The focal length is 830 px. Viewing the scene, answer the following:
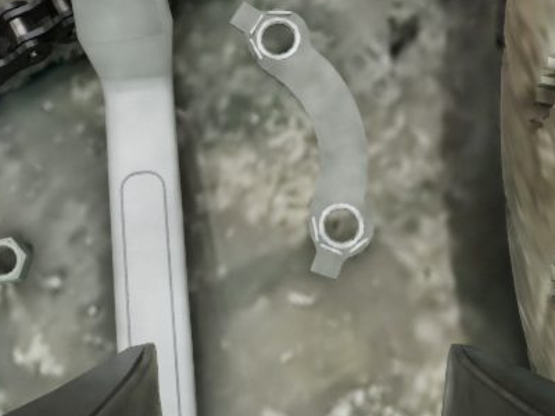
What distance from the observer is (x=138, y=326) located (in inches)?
9.90

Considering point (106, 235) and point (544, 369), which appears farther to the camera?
point (106, 235)

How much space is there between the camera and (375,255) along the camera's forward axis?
0.887 ft

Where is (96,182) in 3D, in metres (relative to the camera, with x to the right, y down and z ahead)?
(-0.060, -0.009, 0.276)

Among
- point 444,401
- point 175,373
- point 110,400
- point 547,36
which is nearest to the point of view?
point 110,400

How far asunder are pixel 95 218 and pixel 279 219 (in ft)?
0.201

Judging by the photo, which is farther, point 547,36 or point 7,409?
point 7,409

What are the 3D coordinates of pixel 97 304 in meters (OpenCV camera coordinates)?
(-0.059, 0.032, 0.271)

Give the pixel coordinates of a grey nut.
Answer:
(0, 244)

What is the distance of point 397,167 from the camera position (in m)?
0.273

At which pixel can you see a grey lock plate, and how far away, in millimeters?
[326,85], 275 millimeters

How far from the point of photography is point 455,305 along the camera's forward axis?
26.8 cm

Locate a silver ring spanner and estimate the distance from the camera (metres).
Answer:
(146, 146), 0.264 metres

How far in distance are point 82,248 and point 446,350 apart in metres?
0.122

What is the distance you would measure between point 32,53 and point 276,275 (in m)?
0.108

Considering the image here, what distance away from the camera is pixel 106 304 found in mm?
271

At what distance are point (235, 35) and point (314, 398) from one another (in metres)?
0.122

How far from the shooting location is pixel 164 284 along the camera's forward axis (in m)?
0.254

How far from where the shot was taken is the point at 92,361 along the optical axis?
270mm

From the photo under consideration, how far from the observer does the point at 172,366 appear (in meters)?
0.249
